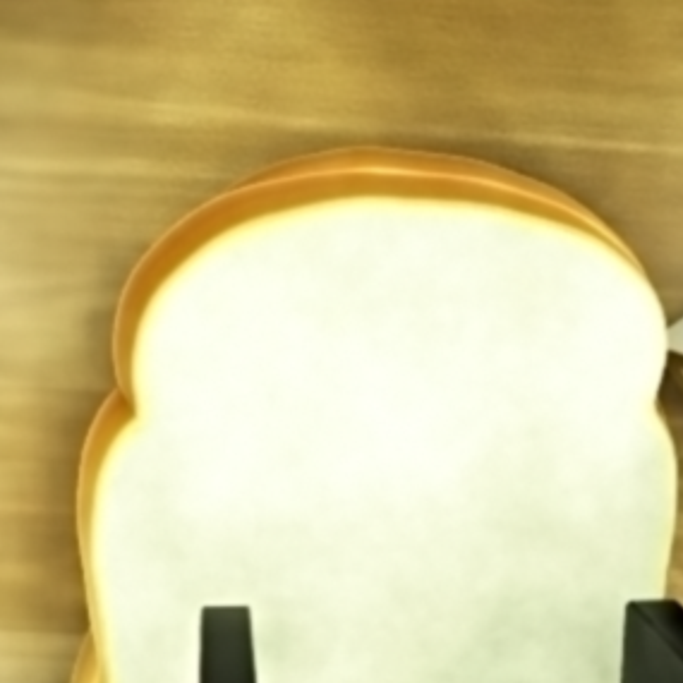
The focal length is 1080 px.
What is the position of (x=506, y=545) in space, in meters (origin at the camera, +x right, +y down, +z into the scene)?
(0.028, 0.036, 0.191)

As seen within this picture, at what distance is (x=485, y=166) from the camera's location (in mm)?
213

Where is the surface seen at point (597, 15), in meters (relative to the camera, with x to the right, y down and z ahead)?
(0.049, -0.063, 0.219)

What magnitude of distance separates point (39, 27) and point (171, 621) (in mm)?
114

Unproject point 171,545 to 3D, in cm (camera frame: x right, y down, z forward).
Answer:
(-2.9, 3.5, 18.3)

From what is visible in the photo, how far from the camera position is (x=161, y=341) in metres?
0.18

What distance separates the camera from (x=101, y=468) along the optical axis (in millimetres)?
180

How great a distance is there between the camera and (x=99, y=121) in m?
0.21

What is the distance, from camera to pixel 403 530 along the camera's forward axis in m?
0.19

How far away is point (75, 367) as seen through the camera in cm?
21.7

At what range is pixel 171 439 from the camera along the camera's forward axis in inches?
7.08

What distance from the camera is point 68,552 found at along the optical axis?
0.22 metres

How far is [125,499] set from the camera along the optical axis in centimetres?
18.0
